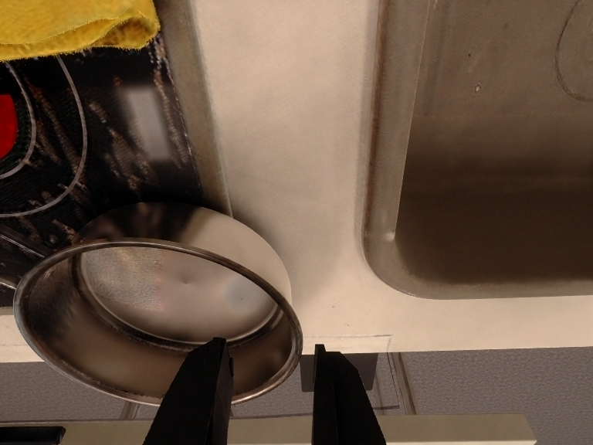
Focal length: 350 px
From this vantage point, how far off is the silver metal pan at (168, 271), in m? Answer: About 0.146 m
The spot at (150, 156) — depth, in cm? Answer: About 11.7 cm
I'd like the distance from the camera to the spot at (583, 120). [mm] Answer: About 181 mm
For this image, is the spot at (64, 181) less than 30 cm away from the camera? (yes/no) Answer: Yes
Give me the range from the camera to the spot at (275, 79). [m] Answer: About 0.106 m
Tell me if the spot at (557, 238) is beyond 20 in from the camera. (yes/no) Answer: No
